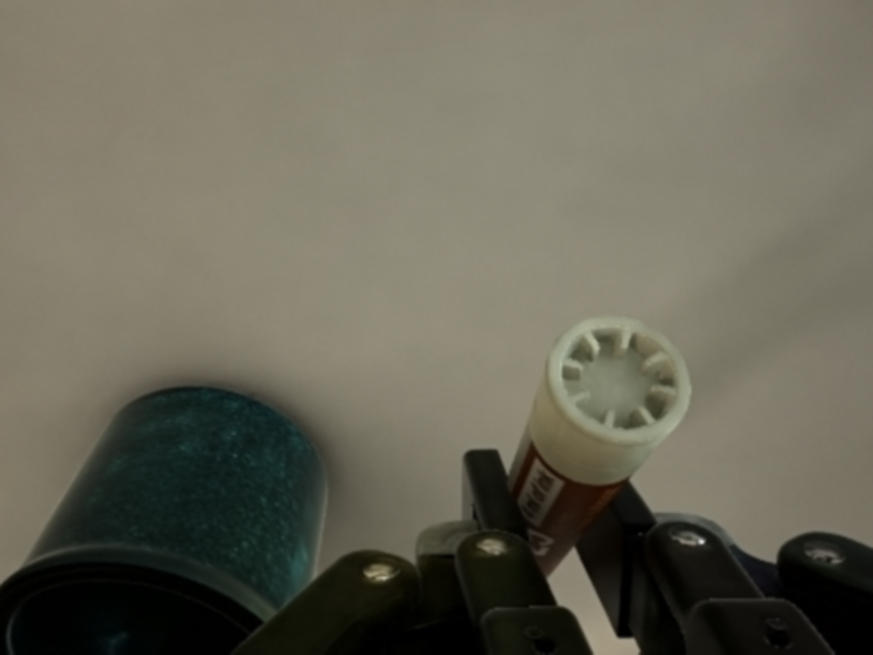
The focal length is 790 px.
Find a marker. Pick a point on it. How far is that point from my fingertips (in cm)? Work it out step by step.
Where the fingertips would meet: at (532, 488), depth ~ 17.0 cm
Marker: at (637, 373), depth ~ 11.2 cm
Forward = object depth - fingertip depth = 11.2 - 17.0 = -5.8 cm
Right of the fingertips ~ 0.4 cm
Down from the fingertips ~ -2.8 cm
Straight-line distance = sqrt(forward**2 + right**2 + down**2) = sqrt((-5.8)**2 + 0.4**2 + (-2.8)**2) = 6.5 cm
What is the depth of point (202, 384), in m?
0.31
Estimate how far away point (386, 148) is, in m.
0.25
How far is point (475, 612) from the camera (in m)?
0.11
